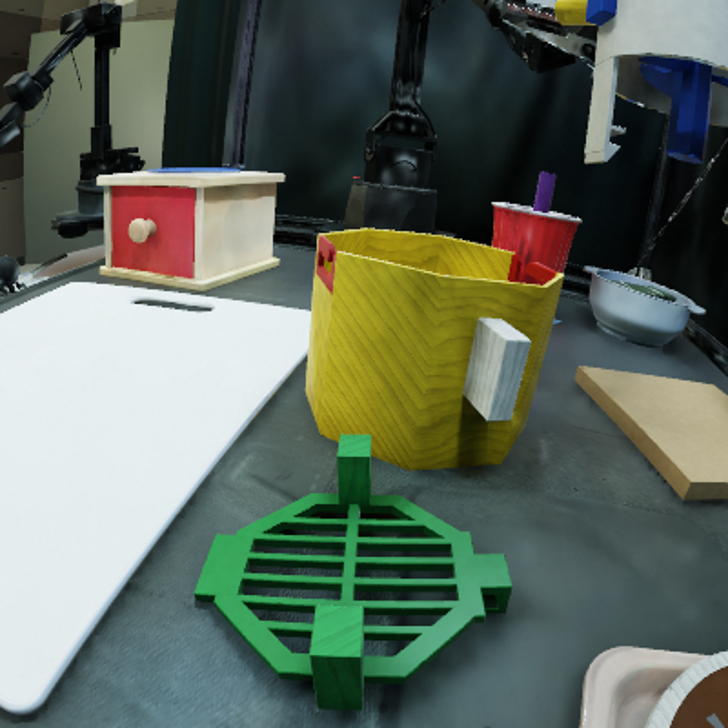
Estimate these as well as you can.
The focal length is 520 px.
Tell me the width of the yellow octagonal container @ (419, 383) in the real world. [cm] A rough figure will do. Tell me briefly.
About 12 centimetres, judging by the image.
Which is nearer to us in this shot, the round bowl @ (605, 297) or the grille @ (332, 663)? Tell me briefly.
The grille, I think.
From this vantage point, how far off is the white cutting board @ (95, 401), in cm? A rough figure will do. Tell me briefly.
24 centimetres.
